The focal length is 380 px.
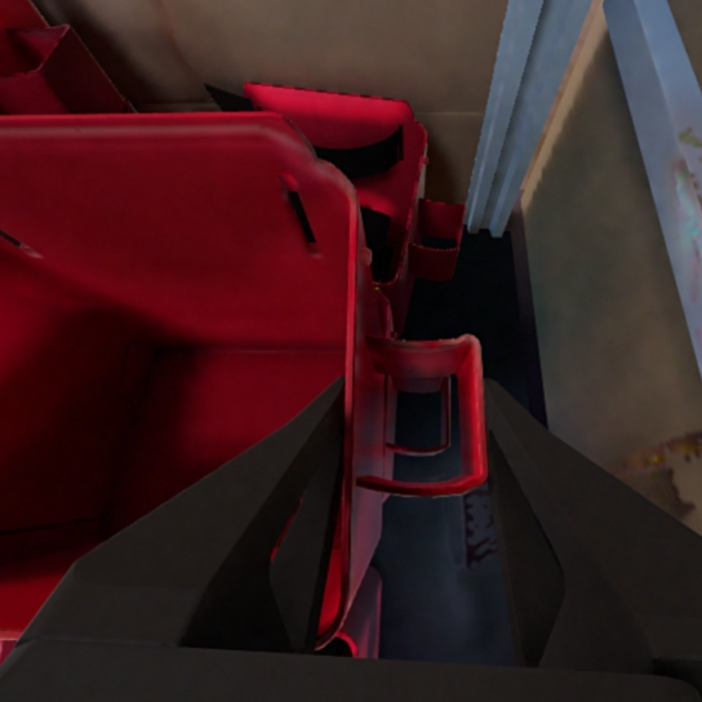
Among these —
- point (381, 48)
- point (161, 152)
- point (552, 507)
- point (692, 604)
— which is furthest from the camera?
point (381, 48)

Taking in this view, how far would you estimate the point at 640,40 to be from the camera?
13.6 centimetres

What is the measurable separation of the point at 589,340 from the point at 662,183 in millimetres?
125

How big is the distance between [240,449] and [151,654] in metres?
0.193

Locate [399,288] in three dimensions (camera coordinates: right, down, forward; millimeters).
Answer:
(37, -48, 264)

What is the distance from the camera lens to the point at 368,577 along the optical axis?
27.4 centimetres

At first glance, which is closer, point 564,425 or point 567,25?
point 567,25

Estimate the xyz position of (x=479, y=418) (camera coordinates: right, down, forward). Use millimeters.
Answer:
(37, 18, 108)

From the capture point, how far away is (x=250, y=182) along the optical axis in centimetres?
10.6

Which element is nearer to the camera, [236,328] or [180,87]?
[236,328]

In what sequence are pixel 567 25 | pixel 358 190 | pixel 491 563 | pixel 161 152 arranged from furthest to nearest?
pixel 358 190 > pixel 491 563 > pixel 567 25 > pixel 161 152

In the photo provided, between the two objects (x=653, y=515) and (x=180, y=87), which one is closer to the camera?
(x=653, y=515)

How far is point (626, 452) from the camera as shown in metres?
0.199

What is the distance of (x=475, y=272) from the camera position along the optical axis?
1.199ft

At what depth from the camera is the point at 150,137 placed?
9.4 centimetres

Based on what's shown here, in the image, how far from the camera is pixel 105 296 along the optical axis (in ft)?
0.624

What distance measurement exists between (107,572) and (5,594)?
0.407 ft

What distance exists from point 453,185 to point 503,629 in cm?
35.3

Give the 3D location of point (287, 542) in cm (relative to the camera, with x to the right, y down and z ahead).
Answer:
(-1.4, 4.4, 10.2)

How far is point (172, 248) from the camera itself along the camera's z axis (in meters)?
0.144

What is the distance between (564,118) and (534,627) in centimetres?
32.6

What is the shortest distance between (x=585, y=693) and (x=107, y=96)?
30.7cm

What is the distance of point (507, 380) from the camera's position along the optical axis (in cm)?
33.3
